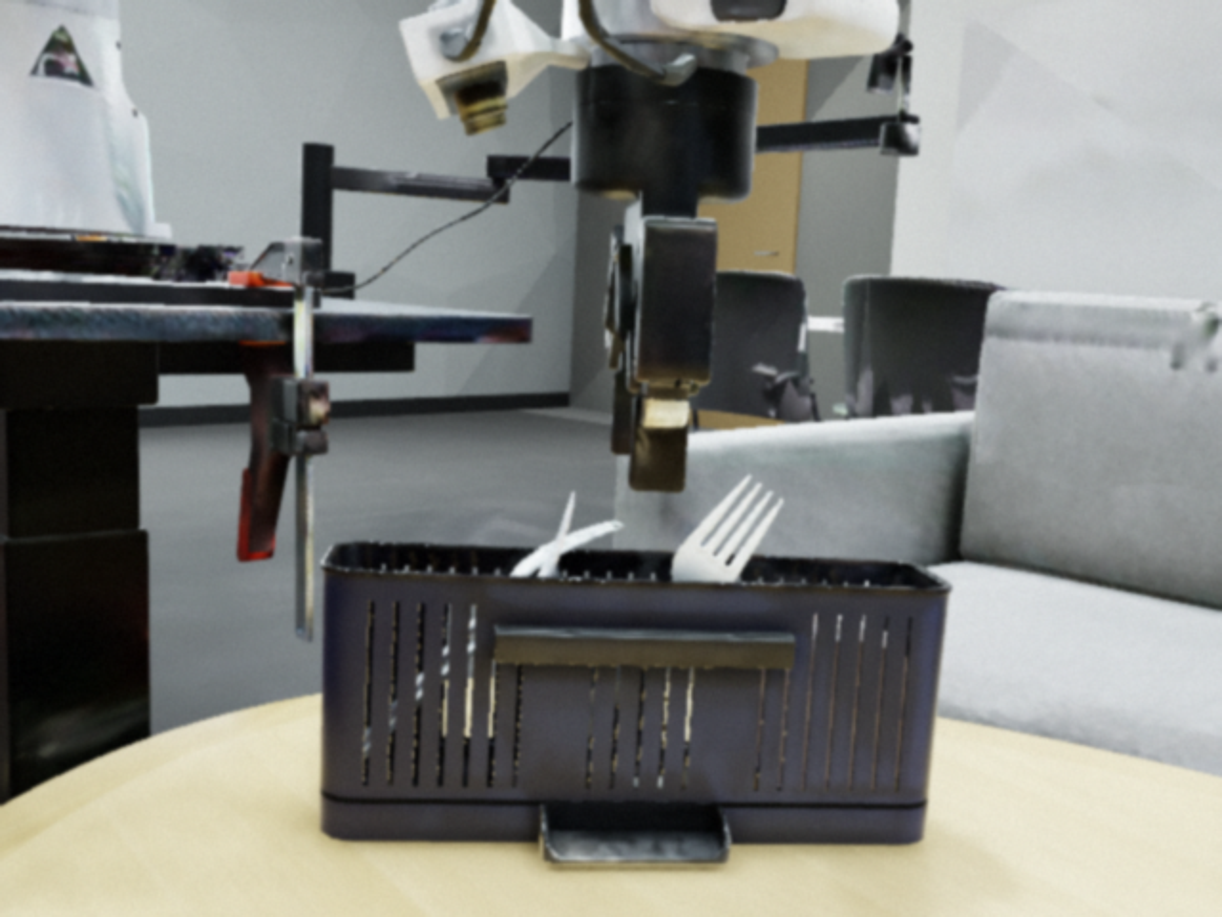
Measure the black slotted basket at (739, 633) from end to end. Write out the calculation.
Real span ≈ 25.2 cm
Edge pixels: (321, 697), (935, 718)
Span in pixels = sqrt((935 - 321)^2 + (718 - 697)^2) = 614 px
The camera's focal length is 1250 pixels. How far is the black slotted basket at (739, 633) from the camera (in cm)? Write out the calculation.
Distance from the camera = focal length * real span / span in pixels = 1250 * 25.2 / 614 = 51.3 cm
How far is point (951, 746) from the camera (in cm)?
65.3
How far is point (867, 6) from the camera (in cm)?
44.8
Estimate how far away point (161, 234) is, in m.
0.895
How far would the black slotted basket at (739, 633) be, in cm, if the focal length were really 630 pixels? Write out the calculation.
Distance from the camera = focal length * real span / span in pixels = 630 * 25.2 / 614 = 25.9 cm
